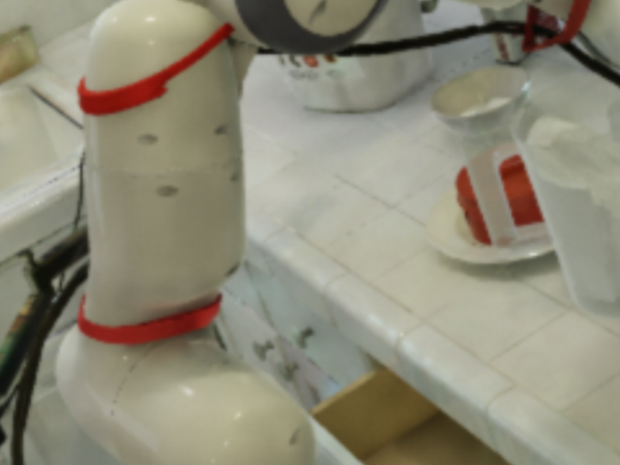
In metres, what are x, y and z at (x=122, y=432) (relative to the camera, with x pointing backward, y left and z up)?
(-0.933, 0.131, -0.140)

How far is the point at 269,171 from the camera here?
5.938 feet

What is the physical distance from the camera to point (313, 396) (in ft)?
6.162

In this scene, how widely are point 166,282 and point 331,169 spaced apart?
2.901 ft

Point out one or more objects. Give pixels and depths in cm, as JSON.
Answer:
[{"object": "clear jug", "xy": [616, 257], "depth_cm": 127.1}]

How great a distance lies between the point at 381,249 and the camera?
61.27 inches

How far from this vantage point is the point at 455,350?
135.5 cm

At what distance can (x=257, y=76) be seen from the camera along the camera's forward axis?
6.882 feet

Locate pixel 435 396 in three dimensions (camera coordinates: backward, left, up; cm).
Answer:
(-137.2, -12.5, -16.5)

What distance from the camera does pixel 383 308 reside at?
1.452 m

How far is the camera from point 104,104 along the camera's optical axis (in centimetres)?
85.9

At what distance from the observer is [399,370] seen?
56.40 inches
